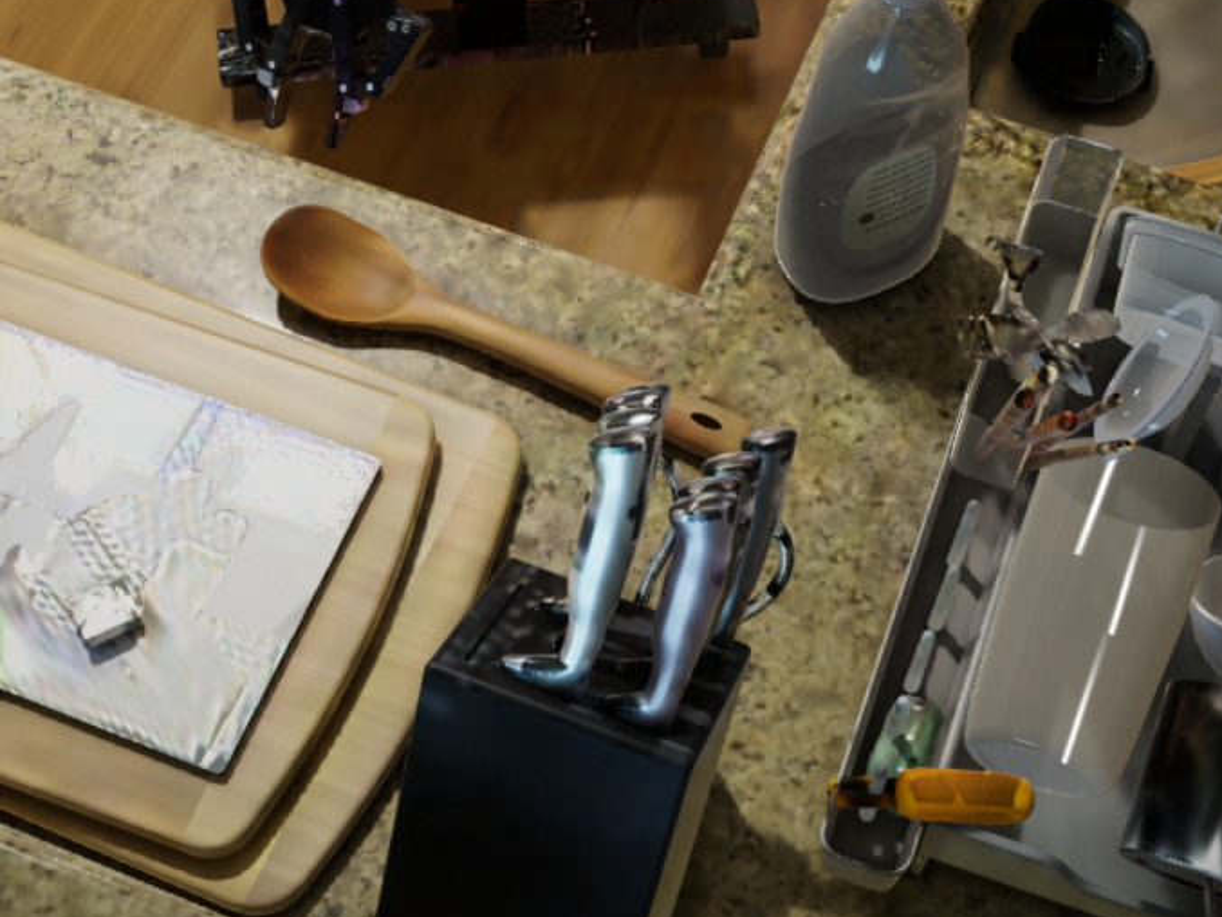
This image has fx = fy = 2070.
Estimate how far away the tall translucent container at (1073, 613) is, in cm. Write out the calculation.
True size ≈ 9.1 cm
Edge pixels: (1002, 589), (1173, 647)
Size in the image = √((1173 − 1002)² + (647 − 589)²) = 181 px
Depth = focal length × true size / size in the image = 2070 × 9.1 / 181 = 104.1 cm
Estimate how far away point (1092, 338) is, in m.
1.055
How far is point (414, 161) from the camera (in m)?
2.338
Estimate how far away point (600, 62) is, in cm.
240.9
